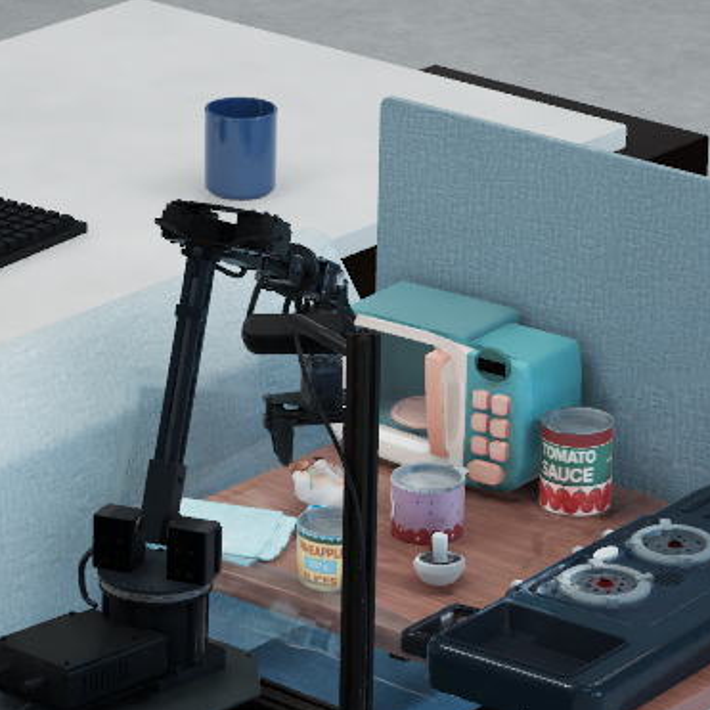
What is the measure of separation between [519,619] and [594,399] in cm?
42.7

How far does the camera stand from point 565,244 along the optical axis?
4.381 metres

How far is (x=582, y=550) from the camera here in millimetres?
4149

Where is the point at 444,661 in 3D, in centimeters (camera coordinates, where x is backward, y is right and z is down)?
(-395.7, 7.5, 25.5)

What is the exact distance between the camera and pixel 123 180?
5.243 metres

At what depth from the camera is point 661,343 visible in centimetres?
434.2

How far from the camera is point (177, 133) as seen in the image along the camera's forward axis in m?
5.404

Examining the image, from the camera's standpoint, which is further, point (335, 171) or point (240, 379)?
point (335, 171)

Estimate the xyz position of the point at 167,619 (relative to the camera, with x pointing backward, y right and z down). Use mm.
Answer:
(-3956, -156, 219)

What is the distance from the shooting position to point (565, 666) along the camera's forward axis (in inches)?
157.12

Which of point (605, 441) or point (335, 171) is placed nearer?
point (605, 441)

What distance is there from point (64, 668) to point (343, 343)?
0.375 m

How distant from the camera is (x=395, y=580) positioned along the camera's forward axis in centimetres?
418.7

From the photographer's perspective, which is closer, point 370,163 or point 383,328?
point 383,328

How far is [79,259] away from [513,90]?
3.207 ft

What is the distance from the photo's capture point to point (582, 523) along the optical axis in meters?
4.317

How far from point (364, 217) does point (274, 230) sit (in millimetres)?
1165
